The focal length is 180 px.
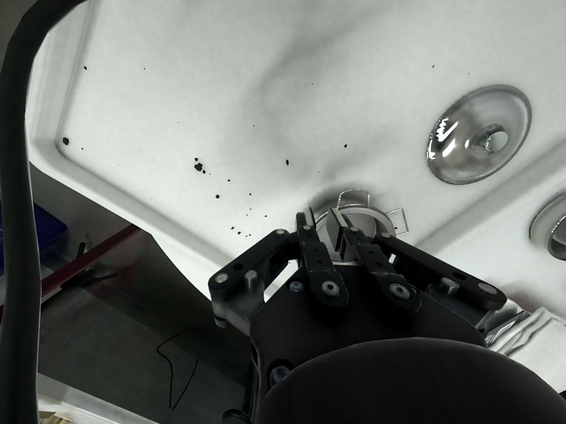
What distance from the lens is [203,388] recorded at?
143.7cm

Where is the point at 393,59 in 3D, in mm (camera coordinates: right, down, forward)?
(101, -138, 167)

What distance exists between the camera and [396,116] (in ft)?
0.610

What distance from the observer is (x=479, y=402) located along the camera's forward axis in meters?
0.028

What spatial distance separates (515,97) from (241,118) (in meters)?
0.261

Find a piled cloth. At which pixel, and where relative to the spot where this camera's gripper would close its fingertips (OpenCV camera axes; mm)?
(515,332), offset (288, 160, 83)

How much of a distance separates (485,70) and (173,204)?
353mm

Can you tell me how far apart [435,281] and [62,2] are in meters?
0.190

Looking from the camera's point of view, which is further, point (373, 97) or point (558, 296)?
point (558, 296)

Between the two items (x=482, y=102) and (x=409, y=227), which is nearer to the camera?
(x=482, y=102)

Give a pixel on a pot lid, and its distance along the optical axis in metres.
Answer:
(497,118), 0.173 metres

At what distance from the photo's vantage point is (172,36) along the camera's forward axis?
16.5 cm

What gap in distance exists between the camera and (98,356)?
1105 millimetres

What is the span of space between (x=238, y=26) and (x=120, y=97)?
5.37 inches

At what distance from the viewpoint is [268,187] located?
0.222 meters

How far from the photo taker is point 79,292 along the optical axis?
3.915 feet

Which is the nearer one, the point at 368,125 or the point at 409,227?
the point at 368,125

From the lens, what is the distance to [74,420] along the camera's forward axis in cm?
52.4

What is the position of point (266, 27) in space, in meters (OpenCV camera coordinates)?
(-0.015, -0.161, 0.160)
